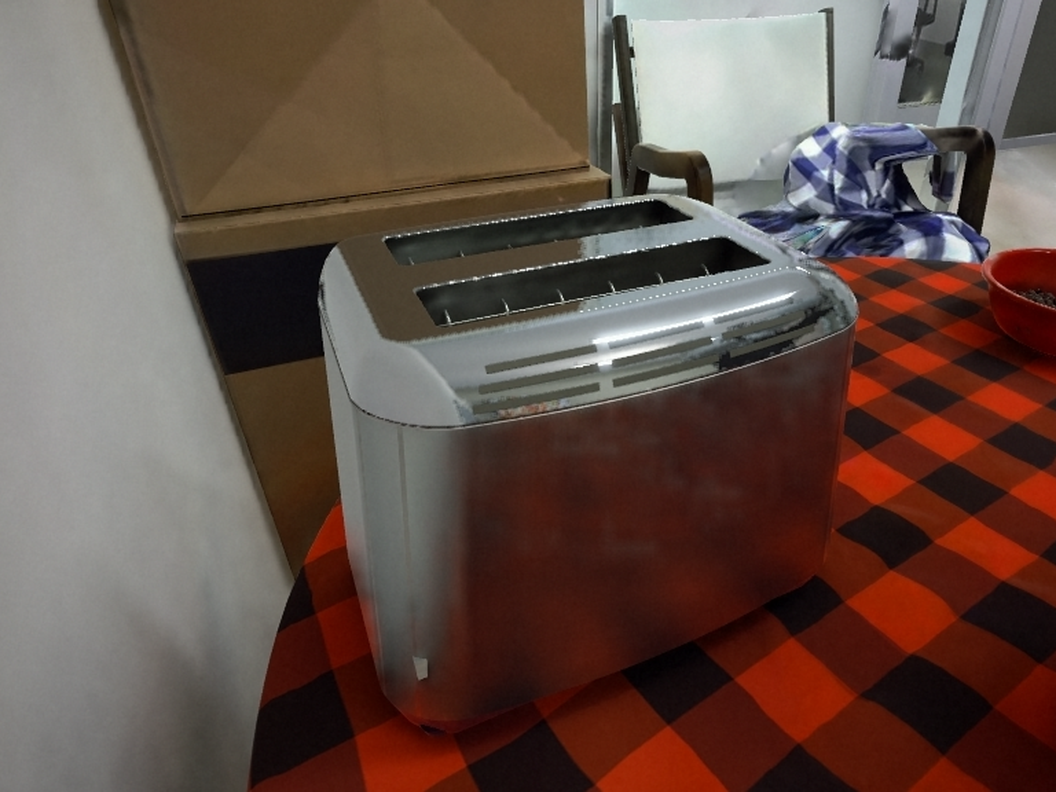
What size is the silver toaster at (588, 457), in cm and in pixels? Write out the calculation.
True size: about 20.8 cm
Edge pixels: (341, 493), (844, 421)
Size in the image = sqrt((844 - 341)^2 + (493 - 421)^2) = 508 px
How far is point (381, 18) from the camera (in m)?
0.82
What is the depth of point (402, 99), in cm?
87.5
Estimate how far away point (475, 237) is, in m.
0.32
